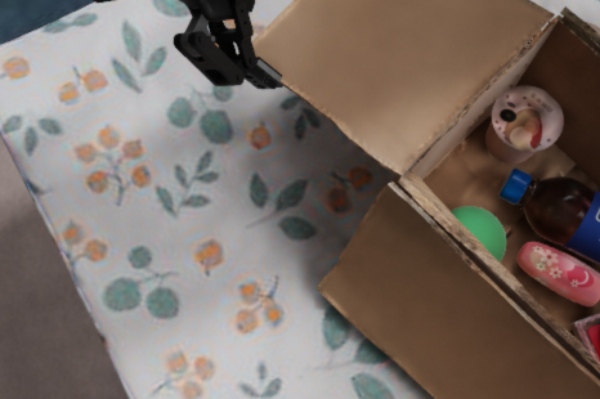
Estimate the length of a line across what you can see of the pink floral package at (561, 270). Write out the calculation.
Actual size ≈ 3.5 cm
Edges: (552, 290), (570, 254)
Size in the image = √((570 - 552)² + (290 - 254)²) = 40 px
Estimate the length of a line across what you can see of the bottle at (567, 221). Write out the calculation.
Actual size ≈ 5.6 cm
Edges: (557, 243), (585, 184)
Size in the image = √((585 - 557)² + (243 - 184)²) = 65 px
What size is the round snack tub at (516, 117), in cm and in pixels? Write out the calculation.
Actual size ≈ 7.5 cm
Edges: (485, 142), (557, 102)
Size in the image = √((557 - 485)² + (142 - 102)²) = 82 px
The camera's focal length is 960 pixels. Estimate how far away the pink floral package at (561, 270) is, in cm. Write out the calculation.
Distance from the camera = focal length × actual size / size in the image = 960 × 3.5 / 40 = 84.0 cm
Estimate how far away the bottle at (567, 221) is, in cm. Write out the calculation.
Distance from the camera = focal length × actual size / size in the image = 960 × 5.6 / 65 = 82.7 cm
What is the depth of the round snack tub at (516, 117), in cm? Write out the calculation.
Distance from the camera = focal length × actual size / size in the image = 960 × 7.5 / 82 = 87.8 cm
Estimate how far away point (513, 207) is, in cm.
88.6
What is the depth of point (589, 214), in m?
0.821
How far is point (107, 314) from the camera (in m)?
0.894
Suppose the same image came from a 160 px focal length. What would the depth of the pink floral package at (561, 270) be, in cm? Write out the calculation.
Distance from the camera = focal length × actual size / size in the image = 160 × 3.5 / 40 = 14.0 cm
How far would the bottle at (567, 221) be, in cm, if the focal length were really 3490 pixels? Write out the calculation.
Distance from the camera = focal length × actual size / size in the image = 3490 × 5.6 / 65 = 300.7 cm
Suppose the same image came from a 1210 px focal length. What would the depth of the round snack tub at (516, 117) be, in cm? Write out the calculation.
Distance from the camera = focal length × actual size / size in the image = 1210 × 7.5 / 82 = 110.7 cm
